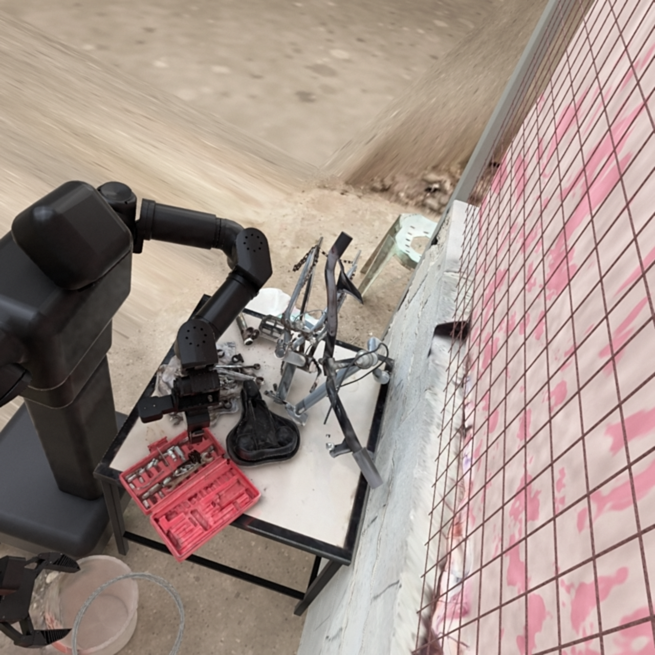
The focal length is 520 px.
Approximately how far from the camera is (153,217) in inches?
45.50

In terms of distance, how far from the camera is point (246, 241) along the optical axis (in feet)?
3.907

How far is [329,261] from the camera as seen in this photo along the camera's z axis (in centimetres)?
115.1

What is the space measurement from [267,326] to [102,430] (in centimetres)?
55.5

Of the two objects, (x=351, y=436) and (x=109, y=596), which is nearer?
(x=351, y=436)

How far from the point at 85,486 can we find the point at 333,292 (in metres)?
0.978

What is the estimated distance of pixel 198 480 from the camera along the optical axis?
1.294 meters

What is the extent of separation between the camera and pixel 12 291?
2.915 feet

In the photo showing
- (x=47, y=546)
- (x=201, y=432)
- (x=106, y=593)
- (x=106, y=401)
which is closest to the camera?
(x=201, y=432)

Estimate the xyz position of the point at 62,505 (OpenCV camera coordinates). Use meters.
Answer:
(-0.802, 0.539, 1.583)

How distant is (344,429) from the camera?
1.125 m

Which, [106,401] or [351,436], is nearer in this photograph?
[351,436]

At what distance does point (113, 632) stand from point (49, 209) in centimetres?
136.4

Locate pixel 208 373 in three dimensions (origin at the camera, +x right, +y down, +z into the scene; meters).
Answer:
(-0.259, 0.101, 1.140)

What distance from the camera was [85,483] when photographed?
151.6 cm

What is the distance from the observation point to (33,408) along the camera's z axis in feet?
4.065

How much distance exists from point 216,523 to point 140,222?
28.11 inches
